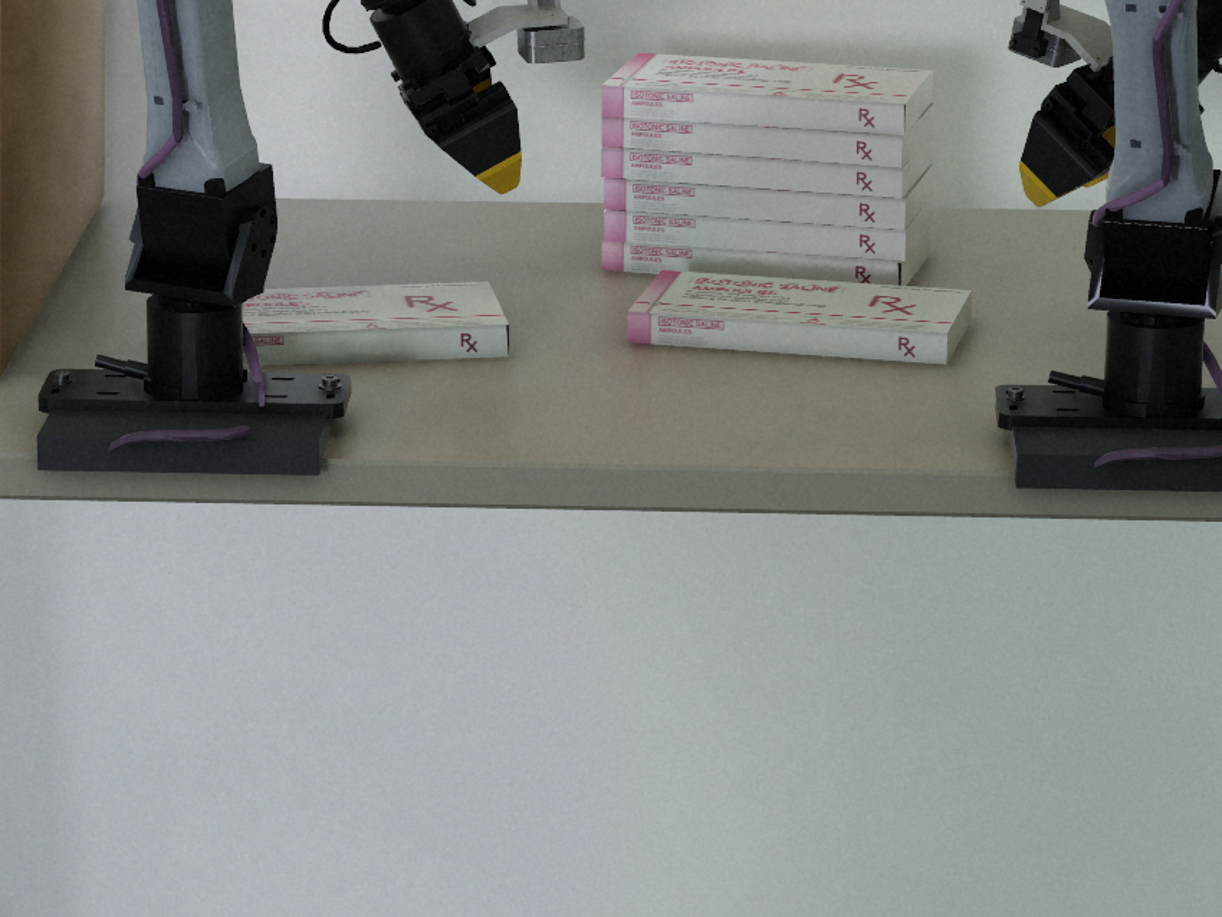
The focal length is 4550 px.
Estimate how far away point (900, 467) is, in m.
2.887
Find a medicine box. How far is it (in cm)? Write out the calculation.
Position in the image: (883, 337)
Edges: (632, 305), (967, 327)
Size in the image = sqrt((967 - 632)^2 + (327 - 305)^2) = 336 px
True size ≈ 23.1 cm
Distance from the camera = focal length * true size / size in the image = 4550 * 23.1 / 336 = 312.8 cm
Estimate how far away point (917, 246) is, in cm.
333.2
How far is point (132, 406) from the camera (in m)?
2.945
